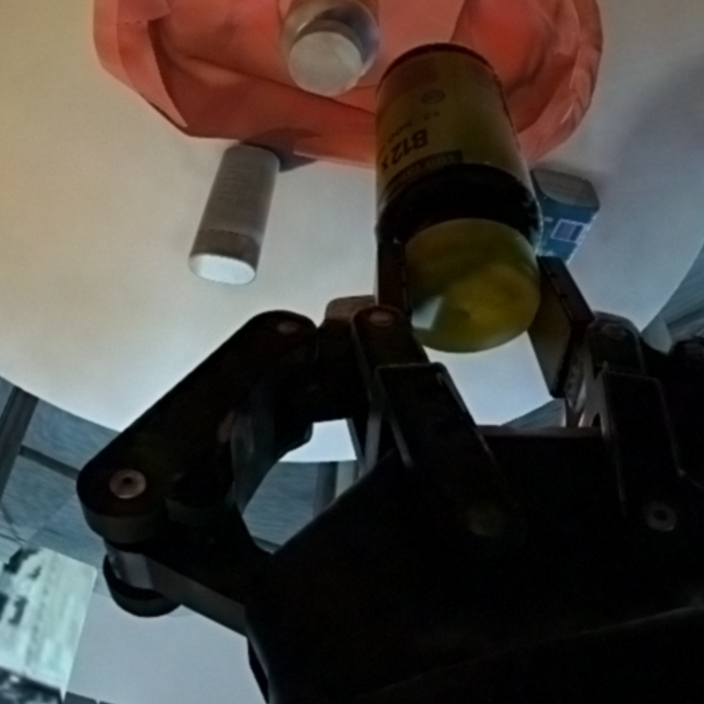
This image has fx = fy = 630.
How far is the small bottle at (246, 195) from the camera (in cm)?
44.0
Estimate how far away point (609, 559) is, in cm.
7.3
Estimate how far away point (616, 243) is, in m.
0.52
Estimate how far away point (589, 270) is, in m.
0.54
